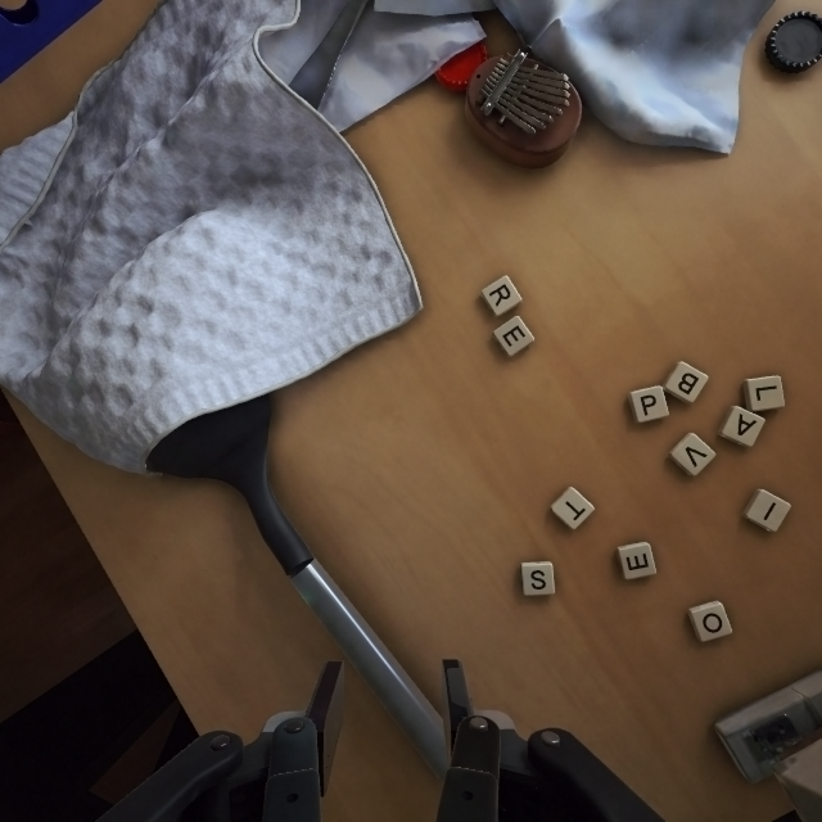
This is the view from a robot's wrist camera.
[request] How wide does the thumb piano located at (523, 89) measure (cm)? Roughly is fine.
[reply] 7 centimetres
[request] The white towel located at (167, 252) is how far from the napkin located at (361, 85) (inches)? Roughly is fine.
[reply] 6 inches
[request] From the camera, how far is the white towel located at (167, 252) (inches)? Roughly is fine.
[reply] 10 inches
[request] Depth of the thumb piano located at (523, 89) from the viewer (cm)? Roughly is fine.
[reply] 26 centimetres
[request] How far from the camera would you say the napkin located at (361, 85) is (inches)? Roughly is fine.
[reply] 11 inches
